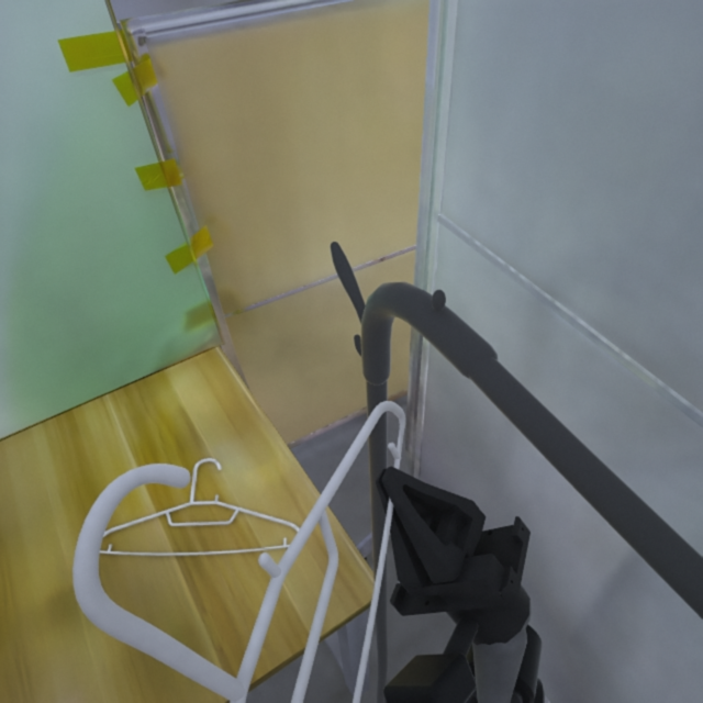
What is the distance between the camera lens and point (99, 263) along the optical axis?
113.1cm

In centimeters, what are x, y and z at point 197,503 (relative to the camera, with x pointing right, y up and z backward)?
(-30.3, -29.9, -106.6)

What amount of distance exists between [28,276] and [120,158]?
295 mm

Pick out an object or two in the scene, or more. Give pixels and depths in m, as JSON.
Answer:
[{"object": "black clothes rack", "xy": [517, 408], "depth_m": 0.289}, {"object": "white plastic hanger", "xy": [138, 639], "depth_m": 0.173}]

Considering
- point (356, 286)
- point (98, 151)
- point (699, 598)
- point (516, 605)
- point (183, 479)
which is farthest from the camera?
point (98, 151)

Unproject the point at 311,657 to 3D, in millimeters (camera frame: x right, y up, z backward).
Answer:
(-19, -145, -258)

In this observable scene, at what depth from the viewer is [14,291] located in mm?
1071

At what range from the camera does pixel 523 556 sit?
1.227 feet

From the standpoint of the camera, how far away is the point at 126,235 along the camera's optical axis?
113.4 cm

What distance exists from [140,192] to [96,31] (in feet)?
0.936

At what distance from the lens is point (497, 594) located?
34.8 centimetres

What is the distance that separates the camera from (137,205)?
1.117m

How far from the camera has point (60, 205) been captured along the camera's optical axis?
3.419ft

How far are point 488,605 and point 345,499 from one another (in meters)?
1.547

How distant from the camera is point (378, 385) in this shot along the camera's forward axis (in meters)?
0.464

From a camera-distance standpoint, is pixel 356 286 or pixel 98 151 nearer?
pixel 356 286

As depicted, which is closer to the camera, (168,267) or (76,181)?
(76,181)

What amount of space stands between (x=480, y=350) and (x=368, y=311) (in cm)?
11.0
